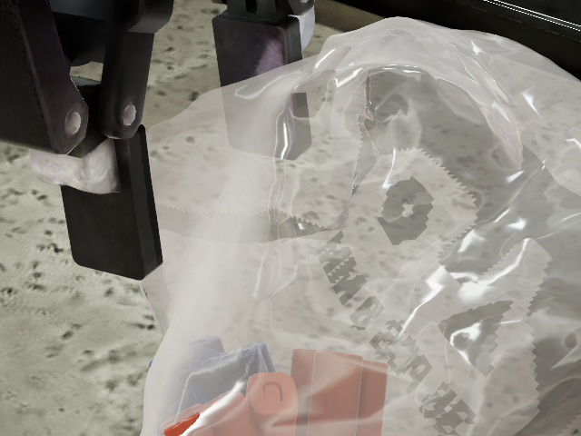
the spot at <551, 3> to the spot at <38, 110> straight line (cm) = 29.2
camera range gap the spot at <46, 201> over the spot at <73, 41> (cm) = 14.9
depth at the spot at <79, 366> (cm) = 51.0
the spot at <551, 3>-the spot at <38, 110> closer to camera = spot at <38, 110>
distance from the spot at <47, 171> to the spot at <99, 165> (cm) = 1.2
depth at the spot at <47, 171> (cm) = 42.6
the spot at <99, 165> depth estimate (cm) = 42.4
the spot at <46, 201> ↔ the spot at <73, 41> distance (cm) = 15.5
